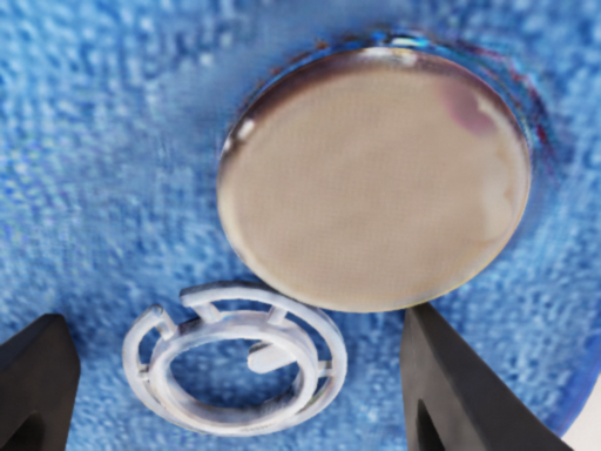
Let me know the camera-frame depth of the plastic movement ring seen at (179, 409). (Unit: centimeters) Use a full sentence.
The z-distance from the camera to the plastic movement ring seen at (179, 409) is 10.1 cm.
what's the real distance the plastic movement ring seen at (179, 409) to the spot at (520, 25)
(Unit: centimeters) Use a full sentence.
The spot at (520, 25) lies at a distance from the plastic movement ring seen at (179, 409) of about 8.1 cm.
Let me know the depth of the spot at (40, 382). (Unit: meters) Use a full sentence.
The distance from the camera to the spot at (40, 382) is 0.084 m.
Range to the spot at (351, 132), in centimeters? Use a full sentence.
The z-distance from the camera to the spot at (351, 132) is 6.8 cm.
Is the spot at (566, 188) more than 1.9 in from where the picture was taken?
yes
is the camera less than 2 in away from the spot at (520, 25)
no
